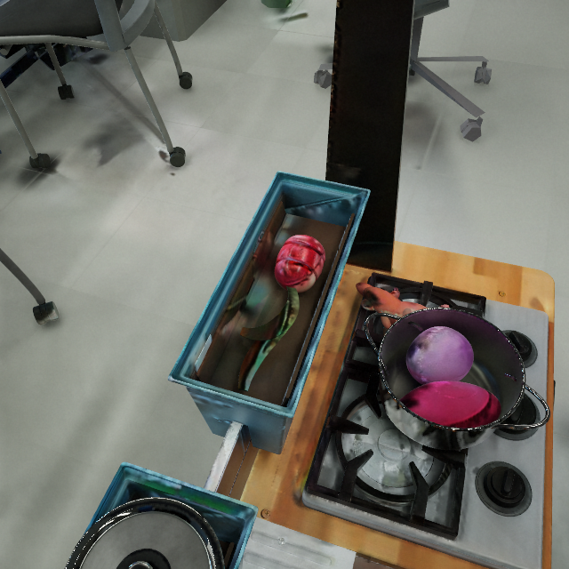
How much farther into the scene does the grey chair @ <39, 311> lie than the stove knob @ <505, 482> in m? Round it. around 0.87 m
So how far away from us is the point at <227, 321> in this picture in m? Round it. around 0.47 m
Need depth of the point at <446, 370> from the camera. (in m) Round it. around 0.50 m
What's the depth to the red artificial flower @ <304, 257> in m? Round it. around 0.49 m
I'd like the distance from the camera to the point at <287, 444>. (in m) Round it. around 0.55 m
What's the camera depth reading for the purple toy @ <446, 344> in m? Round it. around 0.51 m
